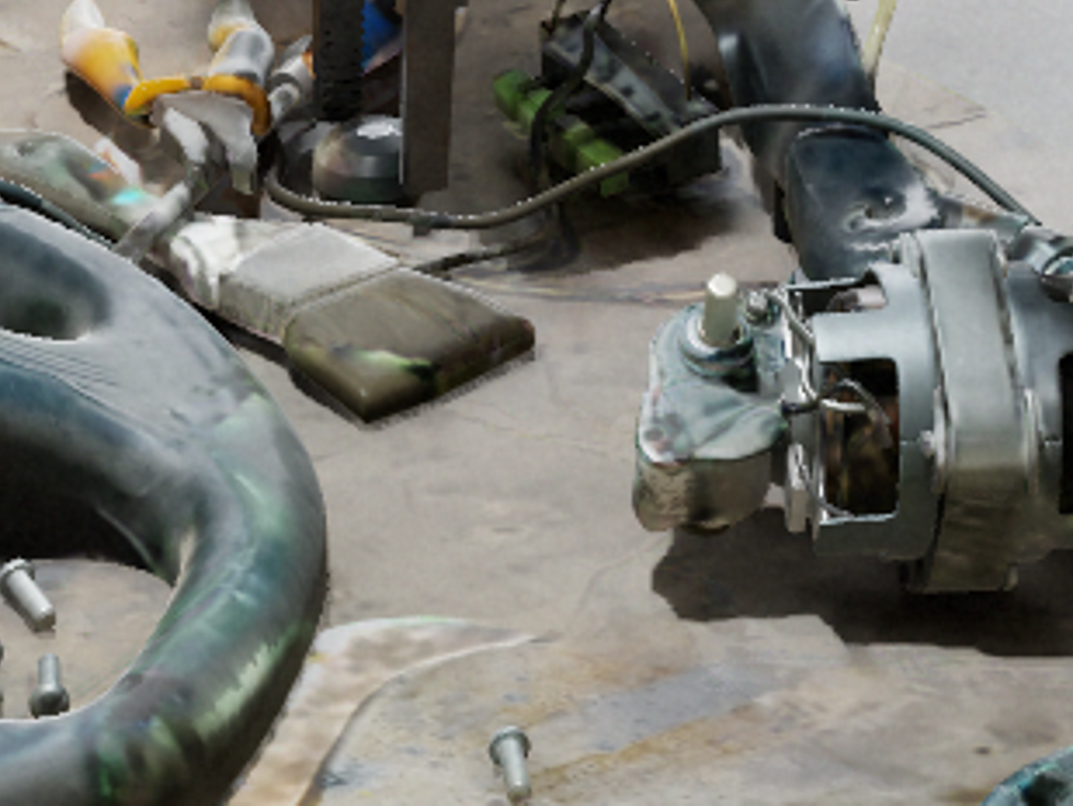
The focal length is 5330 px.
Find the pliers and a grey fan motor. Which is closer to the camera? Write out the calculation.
Pliers: pixel (196, 116), depth ≈ 149.0 cm
Grey fan motor: pixel (967, 376), depth ≈ 126.9 cm
Compare the depths: 126.9 < 149.0
Closer to the camera: grey fan motor
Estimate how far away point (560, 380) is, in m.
1.414
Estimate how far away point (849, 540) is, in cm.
128.0
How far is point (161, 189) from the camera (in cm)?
151.8
